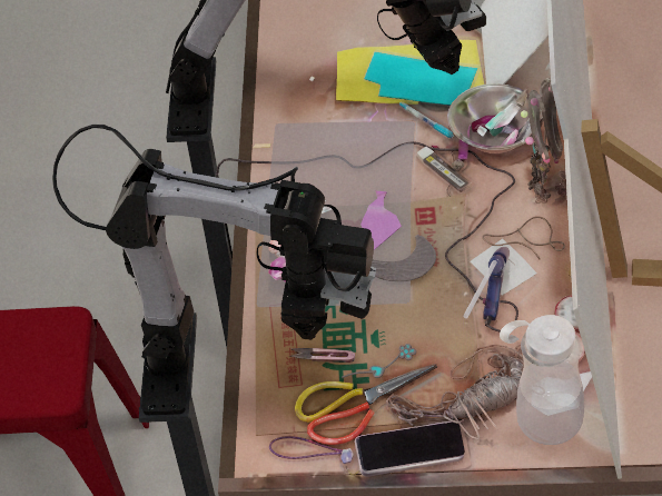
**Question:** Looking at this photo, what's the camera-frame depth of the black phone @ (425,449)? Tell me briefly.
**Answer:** 259 cm, roughly.

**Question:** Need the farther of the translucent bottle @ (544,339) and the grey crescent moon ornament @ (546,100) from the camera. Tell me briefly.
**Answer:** The grey crescent moon ornament, I'd say.

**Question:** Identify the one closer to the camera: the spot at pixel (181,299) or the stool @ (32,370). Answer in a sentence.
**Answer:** The nearer one is the spot at pixel (181,299).

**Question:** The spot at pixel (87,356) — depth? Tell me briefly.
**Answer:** Around 323 cm.

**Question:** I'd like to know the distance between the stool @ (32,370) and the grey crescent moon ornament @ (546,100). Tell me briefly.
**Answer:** About 112 cm apart.

